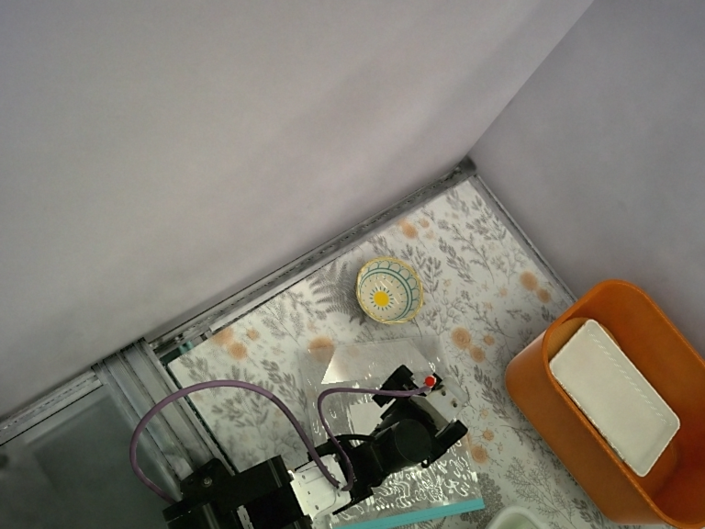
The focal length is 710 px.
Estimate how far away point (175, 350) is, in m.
1.128
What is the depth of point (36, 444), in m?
1.007
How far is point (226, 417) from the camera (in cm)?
109.9
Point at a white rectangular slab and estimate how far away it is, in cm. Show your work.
Position in the image: (645, 426)
Endpoints: (568, 341), (661, 451)
Size in pixels = √((661 - 568)² + (451 - 341)²) = 144 px
Real size ≈ 24.8 cm
Distance from the camera = focal length × real size / size in pixels = 710 × 24.8 / 144 = 122.3 cm
